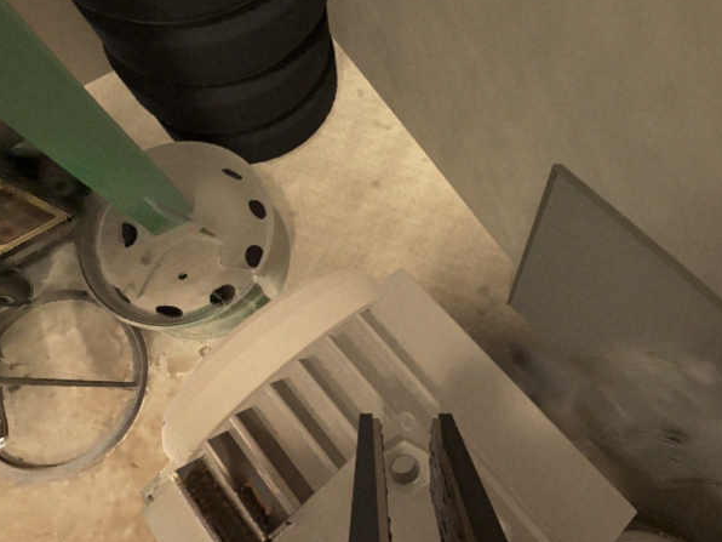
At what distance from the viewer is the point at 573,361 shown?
1.34 meters

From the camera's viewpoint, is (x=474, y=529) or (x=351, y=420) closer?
(x=474, y=529)

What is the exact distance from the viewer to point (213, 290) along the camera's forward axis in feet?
4.00

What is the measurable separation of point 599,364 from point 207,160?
1380 millimetres

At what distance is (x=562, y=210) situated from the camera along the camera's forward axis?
0.83 meters

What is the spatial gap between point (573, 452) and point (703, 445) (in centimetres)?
122.6

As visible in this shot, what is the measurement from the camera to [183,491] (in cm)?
16.3

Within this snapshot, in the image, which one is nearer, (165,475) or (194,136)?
(165,475)

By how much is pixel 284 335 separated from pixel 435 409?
0.239ft

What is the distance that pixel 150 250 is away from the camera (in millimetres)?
1196

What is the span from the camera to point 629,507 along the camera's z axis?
0.590ft

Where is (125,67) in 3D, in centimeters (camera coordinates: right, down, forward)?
(-72.3, -62.4, 126.4)

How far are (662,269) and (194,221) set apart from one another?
1.14 m

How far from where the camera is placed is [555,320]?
4.036 feet

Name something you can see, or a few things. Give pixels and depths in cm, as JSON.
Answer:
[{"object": "hex nut", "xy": [414, 449], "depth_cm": 13.1}, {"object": "flat grey panel", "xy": [631, 280], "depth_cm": 81.8}, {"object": "grey ring", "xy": [90, 460], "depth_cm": 131.4}]

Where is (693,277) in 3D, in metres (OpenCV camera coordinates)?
(0.549, 0.010, 0.685)

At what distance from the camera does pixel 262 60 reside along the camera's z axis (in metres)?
1.17

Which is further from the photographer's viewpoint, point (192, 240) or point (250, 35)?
point (192, 240)
